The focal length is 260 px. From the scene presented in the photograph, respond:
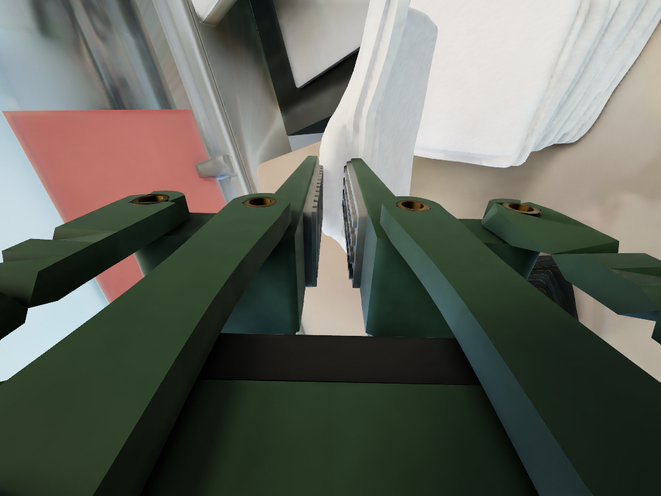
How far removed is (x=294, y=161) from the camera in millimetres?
587

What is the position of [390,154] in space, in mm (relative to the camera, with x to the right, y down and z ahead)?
(48, -74, 205)

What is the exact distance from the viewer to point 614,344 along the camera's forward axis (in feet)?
1.12

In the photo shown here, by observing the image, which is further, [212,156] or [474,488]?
[212,156]

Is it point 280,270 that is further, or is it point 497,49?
point 497,49

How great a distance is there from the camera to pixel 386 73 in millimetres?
99

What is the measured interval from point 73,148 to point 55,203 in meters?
0.11

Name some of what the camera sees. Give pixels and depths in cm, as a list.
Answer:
- folded black towel (549, 274): 32.3 cm
- folded white towel (571, 117): 27.3 cm

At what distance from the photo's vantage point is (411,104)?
208mm

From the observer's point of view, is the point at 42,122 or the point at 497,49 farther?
the point at 42,122

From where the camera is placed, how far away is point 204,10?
56.4 cm

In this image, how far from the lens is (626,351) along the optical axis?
0.34 metres

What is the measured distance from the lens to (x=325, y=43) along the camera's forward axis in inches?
22.57

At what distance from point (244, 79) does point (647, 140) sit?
0.78 metres

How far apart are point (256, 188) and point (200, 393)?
743 mm

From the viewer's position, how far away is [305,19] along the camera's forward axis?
1.906 feet

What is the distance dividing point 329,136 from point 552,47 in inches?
10.38

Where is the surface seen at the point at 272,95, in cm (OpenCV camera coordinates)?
(-17.0, -45.0, 75.7)
